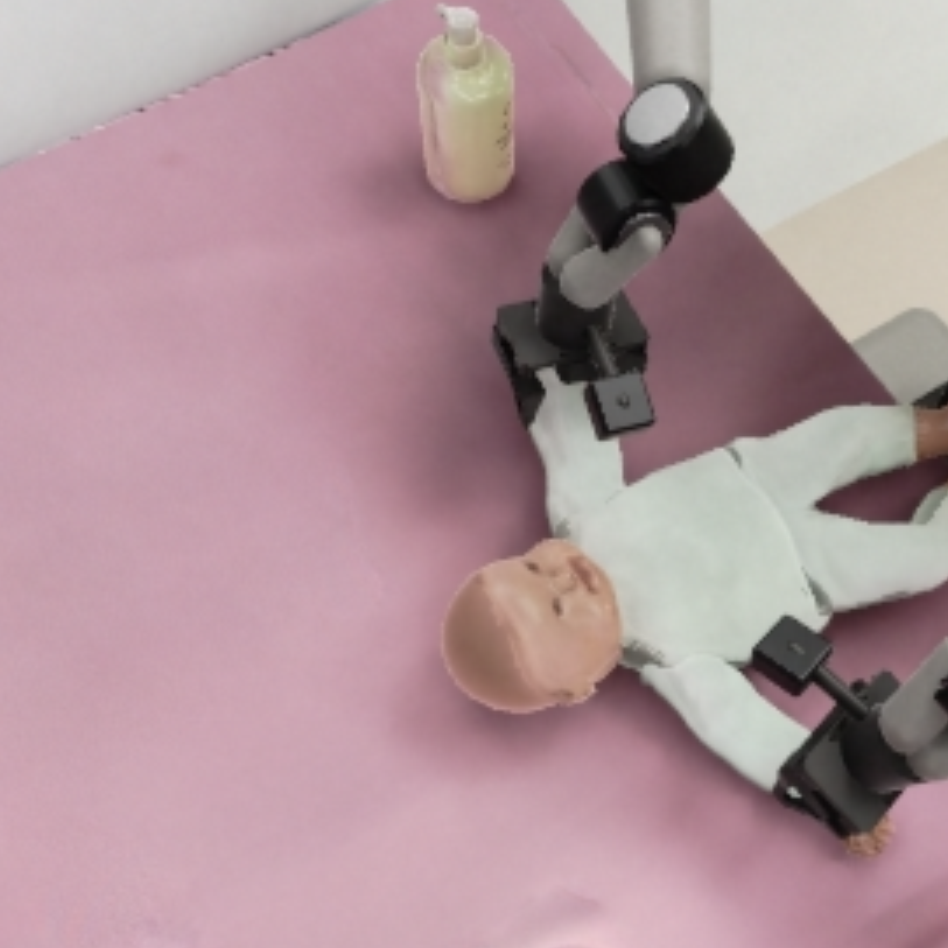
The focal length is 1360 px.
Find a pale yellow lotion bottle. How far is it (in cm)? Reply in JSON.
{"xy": [463, 148], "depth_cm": 116.4}
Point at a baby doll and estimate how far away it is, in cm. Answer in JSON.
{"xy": [512, 627], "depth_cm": 93.4}
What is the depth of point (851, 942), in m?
0.970
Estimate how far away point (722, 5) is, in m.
1.635
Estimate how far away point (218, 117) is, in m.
1.264
